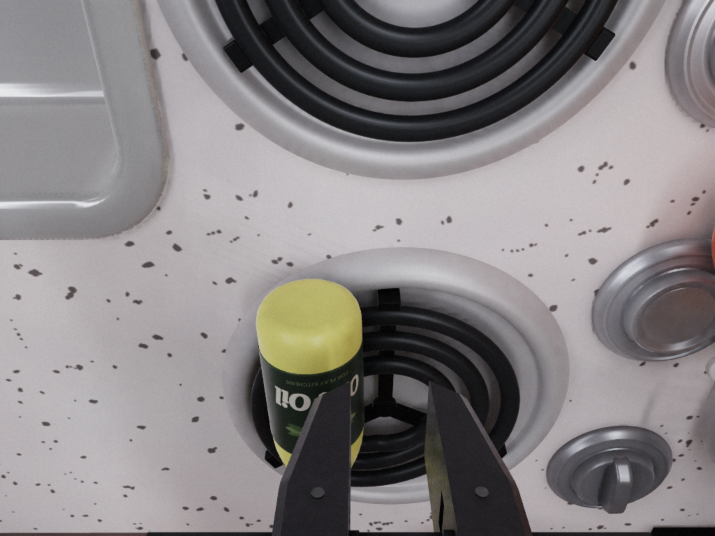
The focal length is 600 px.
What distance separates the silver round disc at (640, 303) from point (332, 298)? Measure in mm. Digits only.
110
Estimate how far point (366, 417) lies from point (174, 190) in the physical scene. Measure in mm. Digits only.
116
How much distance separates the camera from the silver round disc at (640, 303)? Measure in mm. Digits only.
209
